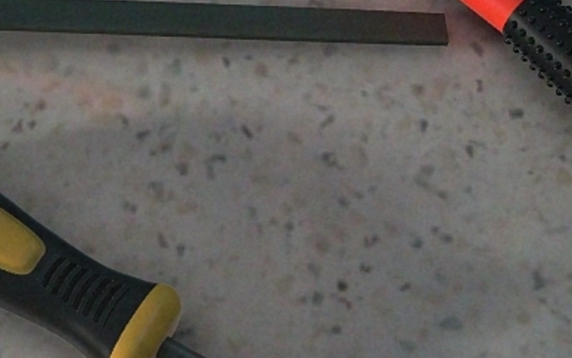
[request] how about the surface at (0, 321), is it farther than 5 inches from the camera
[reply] Yep.
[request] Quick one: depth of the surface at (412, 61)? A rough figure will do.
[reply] About 12 inches.
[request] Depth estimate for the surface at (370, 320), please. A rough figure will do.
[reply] About 10 inches.
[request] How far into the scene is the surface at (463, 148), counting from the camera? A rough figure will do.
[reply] About 11 inches.
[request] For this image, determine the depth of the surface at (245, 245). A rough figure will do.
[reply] About 11 inches.
